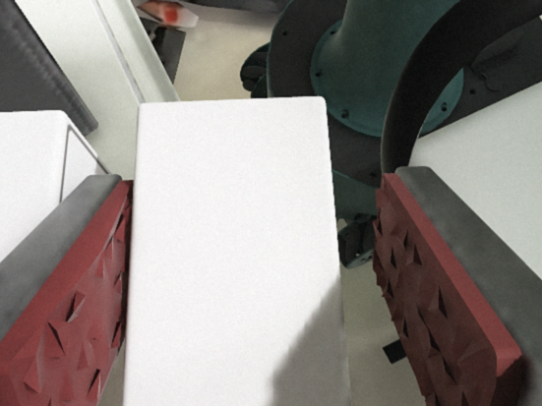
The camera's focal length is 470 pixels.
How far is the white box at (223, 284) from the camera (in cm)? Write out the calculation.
Real size ≈ 2.8 cm
Opposite edges: (127, 284), (341, 284)
Size in pixels = 341 − 127 = 214 px
Depth = focal length × real size ÷ size in pixels = 470 × 2.8 ÷ 214 = 6.1 cm
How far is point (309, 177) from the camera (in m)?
0.064
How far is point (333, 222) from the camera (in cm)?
6.3
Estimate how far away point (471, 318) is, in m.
0.040
